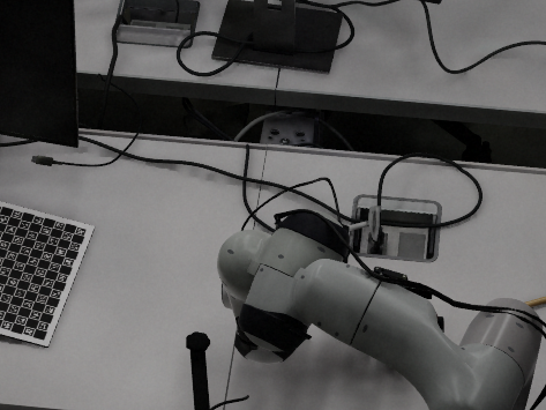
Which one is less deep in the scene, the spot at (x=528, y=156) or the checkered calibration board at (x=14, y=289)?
checkered calibration board at (x=14, y=289)
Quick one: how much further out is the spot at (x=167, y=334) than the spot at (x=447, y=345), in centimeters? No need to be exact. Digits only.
77
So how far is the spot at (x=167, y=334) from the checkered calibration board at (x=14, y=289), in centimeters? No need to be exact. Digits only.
29
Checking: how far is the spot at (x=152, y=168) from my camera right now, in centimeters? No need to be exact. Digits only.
456
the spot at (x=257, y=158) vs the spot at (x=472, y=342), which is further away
spot at (x=257, y=158)
